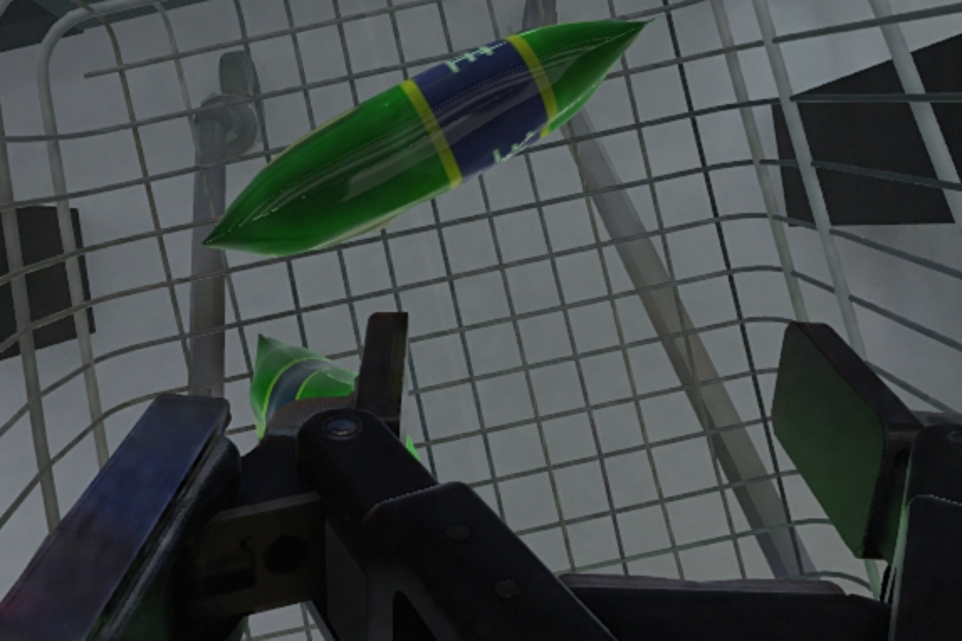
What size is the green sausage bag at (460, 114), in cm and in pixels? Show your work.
Actual size ≈ 16.5 cm
Edge pixels: (223, 249), (627, 21)
Apparent size = √((627 - 223)² + (249 - 21)²) = 464 px
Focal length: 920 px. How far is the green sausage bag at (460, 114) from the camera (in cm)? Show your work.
Depth = focal length × actual size / apparent size = 920 × 16.5 / 464 = 32.7 cm
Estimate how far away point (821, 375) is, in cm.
14.5
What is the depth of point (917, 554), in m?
0.09
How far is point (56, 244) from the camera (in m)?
0.75
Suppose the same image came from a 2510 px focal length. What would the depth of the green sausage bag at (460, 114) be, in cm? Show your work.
Depth = focal length × actual size / apparent size = 2510 × 16.5 / 464 = 89.3 cm
